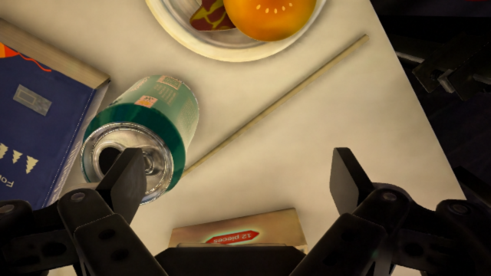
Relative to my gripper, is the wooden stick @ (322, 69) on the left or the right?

right

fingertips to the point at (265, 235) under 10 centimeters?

no

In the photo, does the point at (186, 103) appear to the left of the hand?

yes

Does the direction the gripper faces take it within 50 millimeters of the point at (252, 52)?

yes

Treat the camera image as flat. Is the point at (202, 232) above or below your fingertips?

below

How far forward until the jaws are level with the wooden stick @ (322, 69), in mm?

153 millimeters

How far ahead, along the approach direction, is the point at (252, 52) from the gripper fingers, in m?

0.140 meters

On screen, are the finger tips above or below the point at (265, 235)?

above

